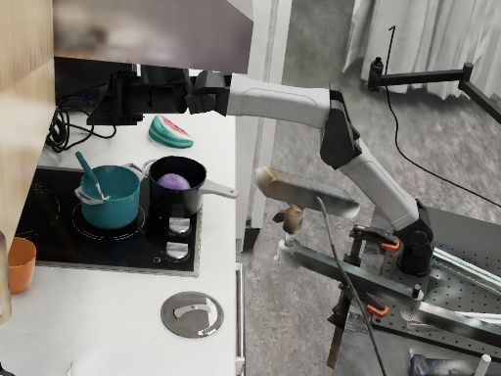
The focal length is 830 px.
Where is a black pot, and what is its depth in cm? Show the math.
Location: (165, 204)
Endpoints: (184, 156), (197, 211)
Size in the image = sqrt((197 - 184)**2 + (211 - 156)**2) = 57 px
Physical size ~ 11.7 cm
Distance = focal length * physical size / size in the image = 830 * 11.7 / 57 = 170.4 cm
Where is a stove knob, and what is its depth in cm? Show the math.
Location: (184, 223)
Endpoints: (168, 225), (189, 225)
Size in the image = 189 - 168 = 21 px
Physical size ~ 4.2 cm
Distance = focal length * physical size / size in the image = 830 * 4.2 / 21 = 166.0 cm
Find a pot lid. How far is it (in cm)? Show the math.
Location: (197, 306)
Endpoints: (160, 314), (224, 314)
Size in the image = 224 - 160 = 64 px
Physical size ~ 11.2 cm
Distance = focal length * physical size / size in the image = 830 * 11.2 / 64 = 145.2 cm
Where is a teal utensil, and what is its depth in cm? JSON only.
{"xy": [82, 162], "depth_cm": 160.3}
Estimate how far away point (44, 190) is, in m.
1.688
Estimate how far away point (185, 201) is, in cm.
163.1
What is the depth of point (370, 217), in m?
3.191
